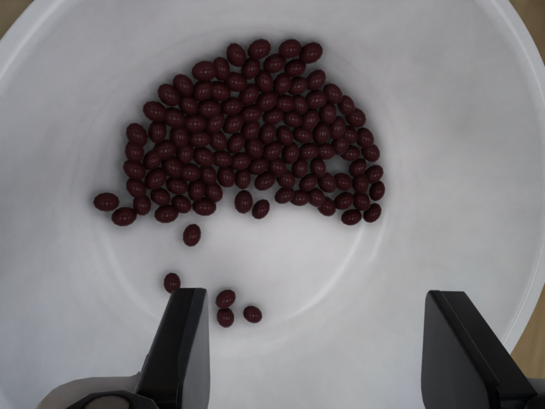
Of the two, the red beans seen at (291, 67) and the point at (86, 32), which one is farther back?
red beans seen at (291, 67)
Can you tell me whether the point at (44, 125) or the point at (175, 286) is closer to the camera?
point at (44, 125)
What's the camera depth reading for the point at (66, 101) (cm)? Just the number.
15.3
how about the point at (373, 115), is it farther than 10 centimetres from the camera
Yes
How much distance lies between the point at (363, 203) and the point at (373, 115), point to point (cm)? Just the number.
2.8
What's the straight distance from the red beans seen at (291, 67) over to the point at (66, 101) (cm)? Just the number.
6.4
